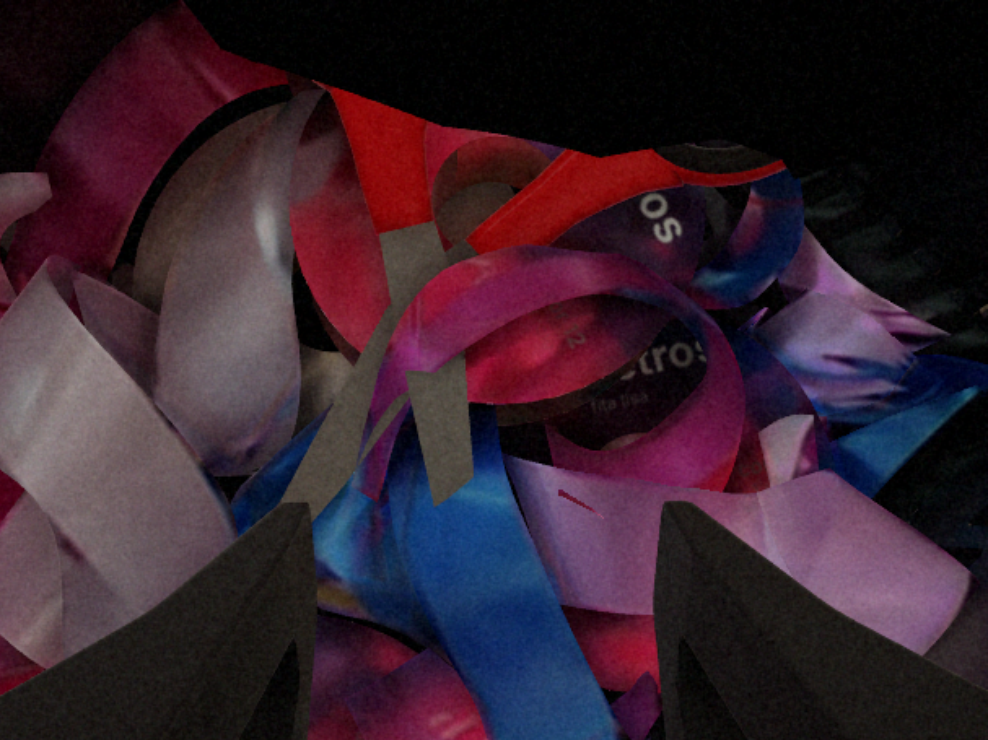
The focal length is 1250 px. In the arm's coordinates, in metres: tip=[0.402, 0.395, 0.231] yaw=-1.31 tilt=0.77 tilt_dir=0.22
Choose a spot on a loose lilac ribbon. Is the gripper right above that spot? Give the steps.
Loose lilac ribbon: pixel (606, 513)
Where the gripper would land: (450, 622)
Gap right in the picture ≈ 0.038 m
Gap up in the picture ≈ 0.027 m
Picture right, in the arm's axes = (cos(yaw), sin(yaw)) = (cos(-1.31), sin(-1.31)) = (0.258, -0.966)
Picture up, in the arm's axes = (-sin(yaw), cos(yaw)) = (0.966, 0.258)
Move = gap right × picture right + gap up × picture up = 0.038 × (0.258, -0.966) + 0.027 × (0.966, 0.258) = (0.036, -0.030) m
Target = tip + move = (0.402, 0.395) + (0.036, -0.030) = (0.438, 0.365) m
Length of the move = √(0.036² + (-0.030)²) = 0.047 m
Lined up (within 0.02 m)? 0.047 ≥ 0.02, so no
